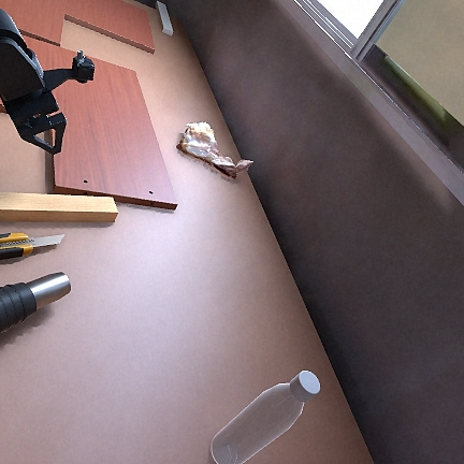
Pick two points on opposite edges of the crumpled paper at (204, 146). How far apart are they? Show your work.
Physical span ≈ 16.2 cm
Edges: (185, 131), (237, 172)
Span in the image = √((237 - 185)² + (172 - 131)²) = 66 px
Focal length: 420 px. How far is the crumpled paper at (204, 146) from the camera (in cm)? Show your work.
Distance from the camera = focal length · physical span / span in the image = 420 · 16.2 / 66 = 103.1 cm
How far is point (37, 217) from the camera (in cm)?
67.4
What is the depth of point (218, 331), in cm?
70.0
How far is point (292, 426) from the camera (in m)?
0.639
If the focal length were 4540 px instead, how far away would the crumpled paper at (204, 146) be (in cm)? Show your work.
Distance from the camera = focal length · physical span / span in the image = 4540 · 16.2 / 66 = 1114.4 cm
